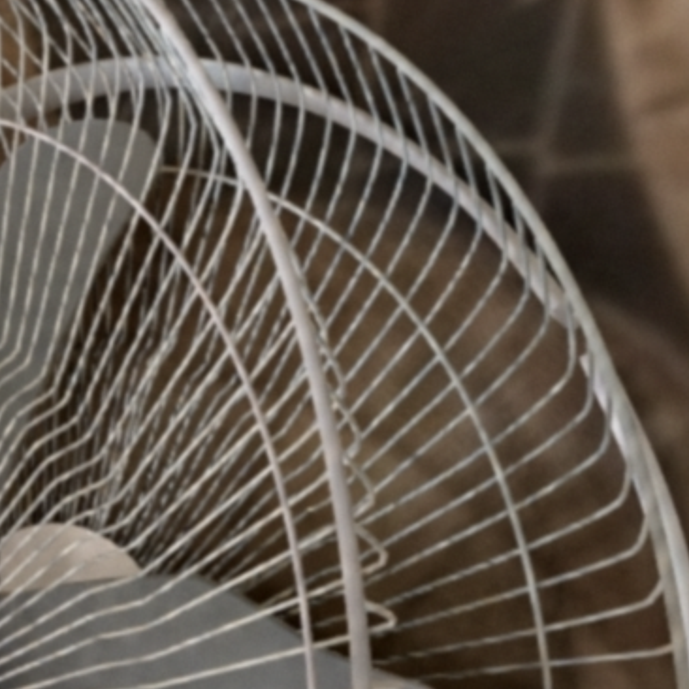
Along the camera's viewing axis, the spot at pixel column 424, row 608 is 24.1 centimetres out.
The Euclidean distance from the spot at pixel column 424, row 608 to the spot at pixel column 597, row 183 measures 11.4 centimetres.
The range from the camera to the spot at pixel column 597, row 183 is 24.7 centimetres.
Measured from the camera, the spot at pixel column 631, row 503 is 21.9 centimetres away.
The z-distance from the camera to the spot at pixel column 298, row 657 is 20.2 centimetres.
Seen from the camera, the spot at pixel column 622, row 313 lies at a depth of 23.3 centimetres.
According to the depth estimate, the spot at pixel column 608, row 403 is 17.8 centimetres from the camera.
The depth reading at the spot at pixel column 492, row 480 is 22.7 centimetres.
